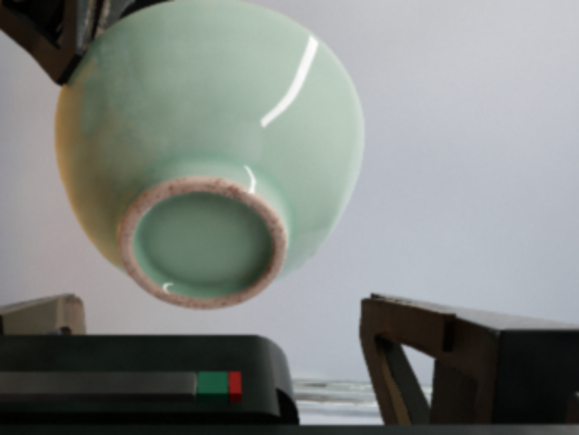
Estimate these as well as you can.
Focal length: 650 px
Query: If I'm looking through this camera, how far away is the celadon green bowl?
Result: 19.5 centimeters
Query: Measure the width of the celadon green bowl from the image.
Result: 10.4 centimeters
